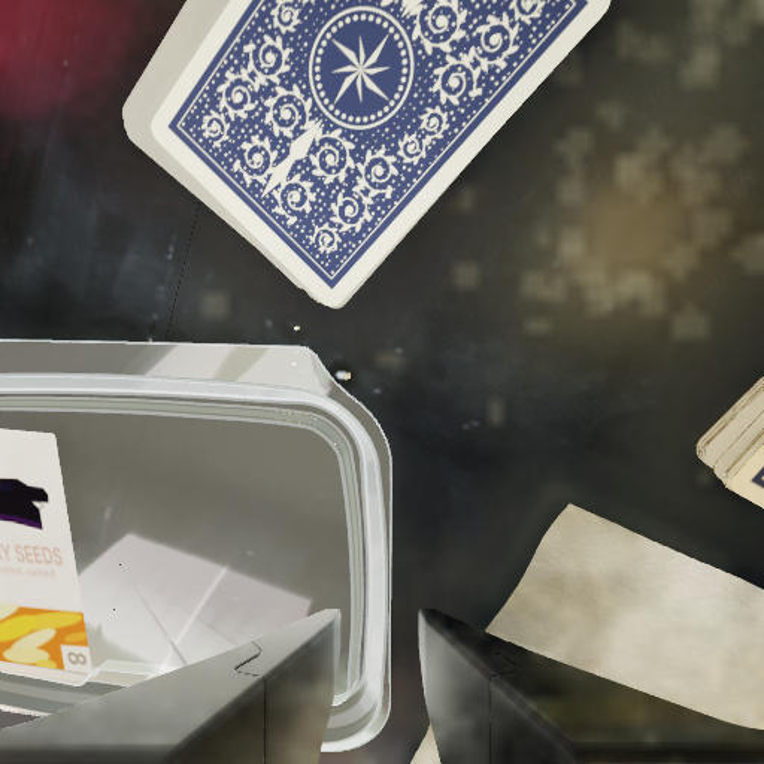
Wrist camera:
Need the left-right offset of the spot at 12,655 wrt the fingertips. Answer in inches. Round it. left: 5 in
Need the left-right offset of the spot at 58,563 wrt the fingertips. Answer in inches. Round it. left: 4 in
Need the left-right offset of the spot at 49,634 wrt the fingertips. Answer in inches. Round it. left: 4 in
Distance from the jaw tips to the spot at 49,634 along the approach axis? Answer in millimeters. approx. 28 mm
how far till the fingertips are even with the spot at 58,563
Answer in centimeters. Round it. approx. 2 cm
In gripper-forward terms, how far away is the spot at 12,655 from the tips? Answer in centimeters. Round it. approx. 3 cm
